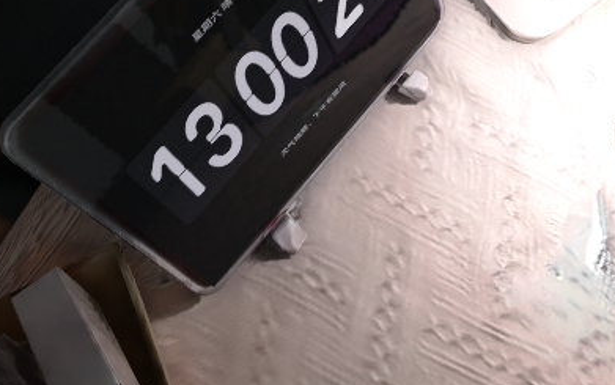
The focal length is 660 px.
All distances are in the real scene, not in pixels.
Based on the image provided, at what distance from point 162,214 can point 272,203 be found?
3.21 inches

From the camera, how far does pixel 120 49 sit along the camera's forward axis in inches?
11.52

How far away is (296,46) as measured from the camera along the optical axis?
0.366 metres

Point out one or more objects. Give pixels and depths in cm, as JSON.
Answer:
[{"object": "black digital clock", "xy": [198, 76], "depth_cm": 32.9}]

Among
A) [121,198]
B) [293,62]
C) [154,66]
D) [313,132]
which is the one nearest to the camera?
[154,66]

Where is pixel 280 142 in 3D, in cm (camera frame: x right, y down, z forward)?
(-1.6, -3.0, 39.2)

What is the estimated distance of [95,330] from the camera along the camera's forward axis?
33.0 centimetres

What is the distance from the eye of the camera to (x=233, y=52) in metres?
0.337

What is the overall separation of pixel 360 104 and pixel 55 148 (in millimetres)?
204

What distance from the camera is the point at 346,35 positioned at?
389mm

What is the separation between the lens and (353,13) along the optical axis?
1.262 ft

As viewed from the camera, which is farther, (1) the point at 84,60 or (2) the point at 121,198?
(2) the point at 121,198

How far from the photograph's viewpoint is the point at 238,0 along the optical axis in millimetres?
325

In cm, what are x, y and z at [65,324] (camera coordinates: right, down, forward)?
(-12.0, 6.5, 32.5)

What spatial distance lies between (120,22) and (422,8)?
21.5cm

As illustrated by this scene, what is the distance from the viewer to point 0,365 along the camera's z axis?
30.4 cm

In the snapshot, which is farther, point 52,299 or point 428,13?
point 428,13

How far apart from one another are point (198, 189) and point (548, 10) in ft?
0.907
